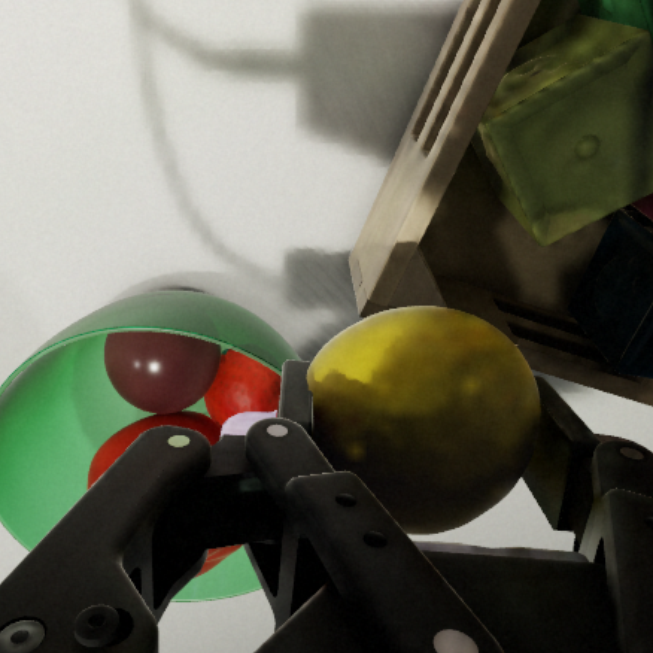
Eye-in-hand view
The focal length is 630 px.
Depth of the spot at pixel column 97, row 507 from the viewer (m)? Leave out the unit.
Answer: 0.094
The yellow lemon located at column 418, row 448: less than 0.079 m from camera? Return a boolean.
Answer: false
